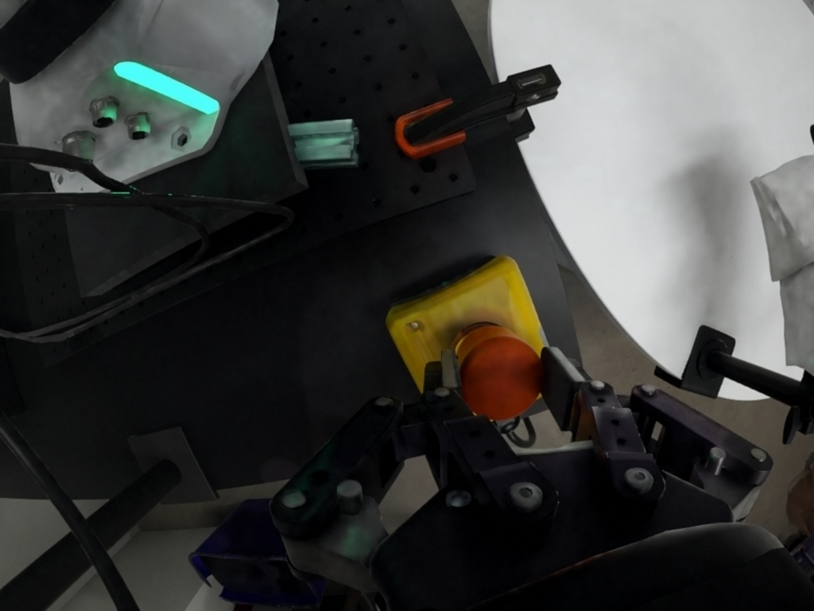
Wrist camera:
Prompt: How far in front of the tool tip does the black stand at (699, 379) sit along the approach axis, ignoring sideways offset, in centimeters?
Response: That'd be 20.2 centimeters.

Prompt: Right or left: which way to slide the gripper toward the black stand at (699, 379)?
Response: From what I can see, right.

